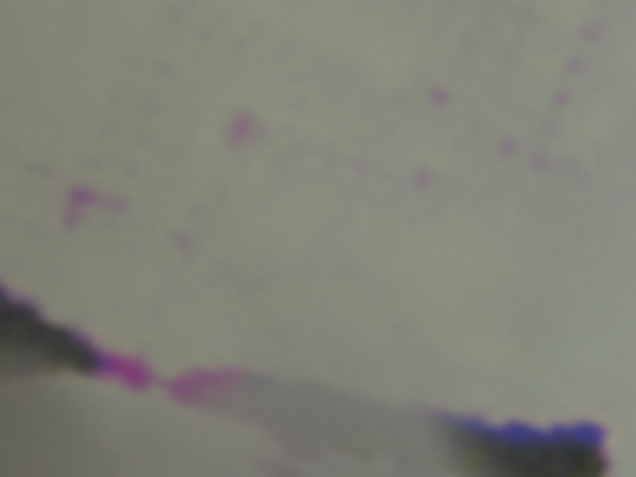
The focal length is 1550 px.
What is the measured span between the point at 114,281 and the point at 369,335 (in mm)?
21

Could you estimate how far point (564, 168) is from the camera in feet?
0.405

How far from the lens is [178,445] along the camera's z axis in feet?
0.426

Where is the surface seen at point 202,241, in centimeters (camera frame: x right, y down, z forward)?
(-0.9, 0.0, 12.6)

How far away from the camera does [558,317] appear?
0.126 meters

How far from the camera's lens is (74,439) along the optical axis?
5.13 inches

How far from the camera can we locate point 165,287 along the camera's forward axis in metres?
0.127

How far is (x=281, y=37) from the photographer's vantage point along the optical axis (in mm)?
122

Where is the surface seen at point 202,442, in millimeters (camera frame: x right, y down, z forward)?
(-10, 17, 130)

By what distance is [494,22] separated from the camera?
121mm

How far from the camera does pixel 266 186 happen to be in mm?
125

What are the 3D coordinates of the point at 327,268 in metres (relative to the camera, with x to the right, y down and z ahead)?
(0.001, 0.002, 0.126)

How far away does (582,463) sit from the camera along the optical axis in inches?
5.06

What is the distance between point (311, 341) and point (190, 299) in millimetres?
11
